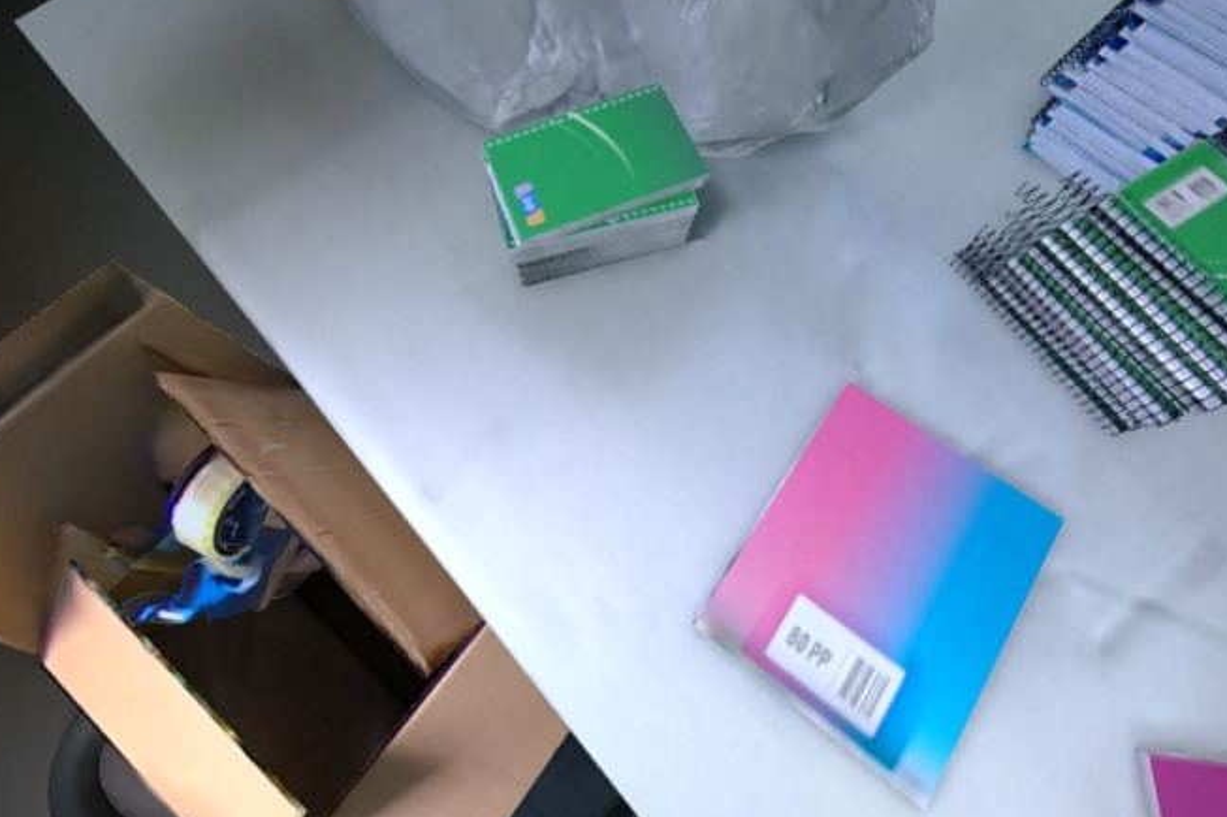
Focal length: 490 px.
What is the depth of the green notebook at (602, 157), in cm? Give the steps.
Physical size: about 13.0 cm
Edge pixels: (502, 193), (685, 128)
Size in pixels = sqrt((685 - 502)^2 + (193 - 128)^2) = 194 px
Distance = focal length * physical size / size in pixels = 490 * 13.0 / 194 = 32.8 cm
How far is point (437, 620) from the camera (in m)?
0.336
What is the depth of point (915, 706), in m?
0.286
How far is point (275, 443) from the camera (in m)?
0.387
